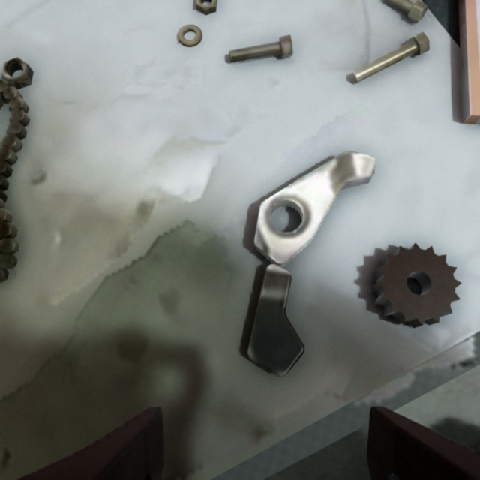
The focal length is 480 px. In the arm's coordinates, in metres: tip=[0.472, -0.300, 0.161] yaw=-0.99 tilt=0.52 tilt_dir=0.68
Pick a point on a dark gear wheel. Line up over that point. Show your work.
Dark gear wheel: pixel (435, 294)
Spot straight below the gripper: (266, 407)
Error right in the image ≈ 0.064 m
Error up in the image ≈ 0.042 m
Image right, in the arm's axes = (cos(yaw), sin(yaw)) = (cos(-0.99), sin(-0.99)) = (0.549, -0.836)
Image up, in the arm's axes = (-sin(yaw), cos(yaw)) = (0.836, 0.549)
Move = error right × image right + error up × image up = 0.064 × (0.549, -0.836) + 0.042 × (0.836, 0.549) = (0.070, -0.030) m
Target = tip + move = (0.472, -0.300) + (0.070, -0.030) = (0.542, -0.330) m
Distance to move = √(0.070² + (-0.030)²) = 0.076 m
Lined up already (within 0.02 m)? 0.076 ≥ 0.02, so no
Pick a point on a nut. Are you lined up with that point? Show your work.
Nut: pixel (206, 9)
Spot straight below the gripper: (266, 407)
Error right in the image ≈ -0.027 m
Error up in the image ≈ 0.181 m
Image right, in the arm's axes = (cos(yaw), sin(yaw)) = (cos(-0.99), sin(-0.99)) = (0.549, -0.836)
Image up, in the arm's axes = (-sin(yaw), cos(yaw)) = (0.836, 0.549)
Move = error right × image right + error up × image up = -0.027 × (0.549, -0.836) + 0.181 × (0.836, 0.549) = (0.136, 0.122) m
Target = tip + move = (0.472, -0.300) + (0.136, 0.122) = (0.608, -0.178) m
Distance to move = √(0.136² + 0.122²) = 0.183 m
Lined up (within 0.02 m)? 0.183 ≥ 0.02, so no
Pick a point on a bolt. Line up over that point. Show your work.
Bolt: pixel (378, 65)
Spot straight below the gripper: (266, 407)
Error right in the image ≈ 0.052 m
Error up in the image ≈ 0.147 m
Image right, in the arm's axes = (cos(yaw), sin(yaw)) = (cos(-0.99), sin(-0.99)) = (0.549, -0.836)
Image up, in the arm's axes = (-sin(yaw), cos(yaw)) = (0.836, 0.549)
Move = error right × image right + error up × image up = 0.052 × (0.549, -0.836) + 0.147 × (0.836, 0.549) = (0.151, 0.037) m
Target = tip + move = (0.472, -0.300) + (0.151, 0.037) = (0.623, -0.263) m
Distance to move = √(0.151² + 0.037²) = 0.155 m
Lined up already (within 0.02 m)? 0.155 ≥ 0.02, so no
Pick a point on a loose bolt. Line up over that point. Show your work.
Loose bolt: pixel (418, 7)
Spot straight below the gripper: (266, 407)
Error right in the image ≈ 0.072 m
Error up in the image ≈ 0.175 m
Image right, in the arm's axes = (cos(yaw), sin(yaw)) = (cos(-0.99), sin(-0.99)) = (0.549, -0.836)
Image up, in the arm's axes = (-sin(yaw), cos(yaw)) = (0.836, 0.549)
Move = error right × image right + error up × image up = 0.072 × (0.549, -0.836) + 0.175 × (0.836, 0.549) = (0.186, 0.036) m
Target = tip + move = (0.472, -0.300) + (0.186, 0.036) = (0.658, -0.264) m
Distance to move = √(0.186² + 0.036²) = 0.189 m
Lined up already (within 0.02 m)? 0.189 ≥ 0.02, so no
